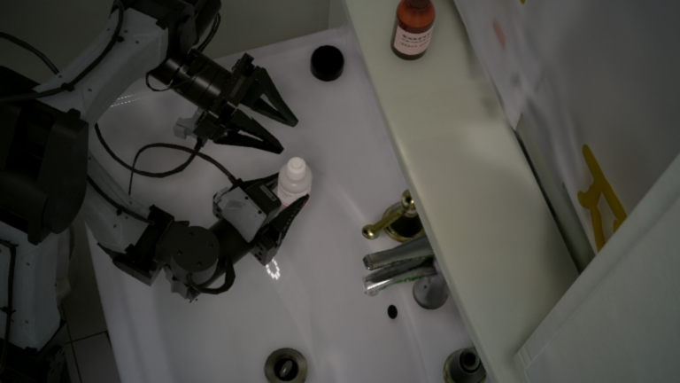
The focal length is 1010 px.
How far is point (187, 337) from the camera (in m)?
1.402
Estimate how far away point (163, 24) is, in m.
1.091
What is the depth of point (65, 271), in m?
1.968
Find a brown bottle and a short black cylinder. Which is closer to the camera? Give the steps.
Brown bottle: at (418, 16), depth ≈ 106.5 cm
Short black cylinder: at (331, 60), depth ≈ 151.8 cm
Depths: 106.5 < 151.8
Closer: brown bottle
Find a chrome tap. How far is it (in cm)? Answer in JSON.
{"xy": [413, 255], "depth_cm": 118.1}
